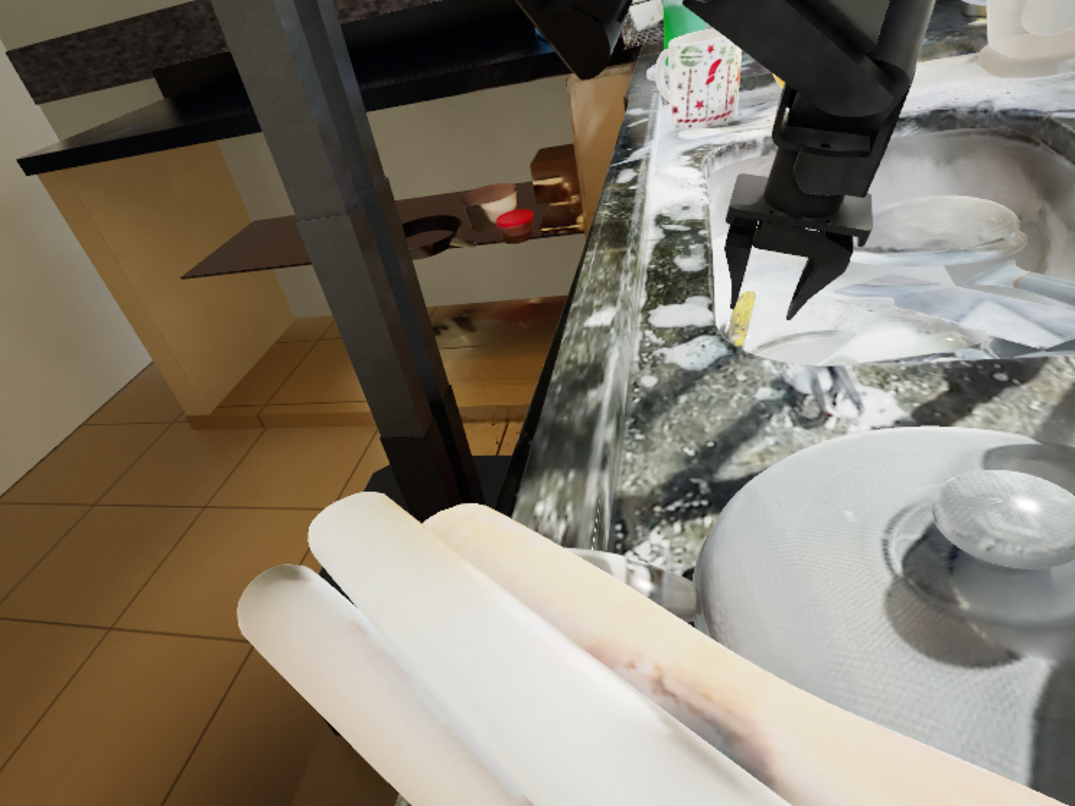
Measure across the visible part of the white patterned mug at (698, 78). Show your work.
Actual span ≈ 11.6 cm
Endpoints: (698, 32), (698, 127)
Span in the image = 127 - 32 = 95 px
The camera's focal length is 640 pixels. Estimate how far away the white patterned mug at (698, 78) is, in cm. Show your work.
Distance = focal length · actual span / span in the image = 640 · 11.6 / 95 = 78.1 cm
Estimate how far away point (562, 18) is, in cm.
85.9
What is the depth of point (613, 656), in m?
0.106
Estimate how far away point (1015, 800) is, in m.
0.075
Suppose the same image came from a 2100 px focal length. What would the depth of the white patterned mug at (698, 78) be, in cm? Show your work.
Distance = focal length · actual span / span in the image = 2100 · 11.6 / 95 = 256.4 cm
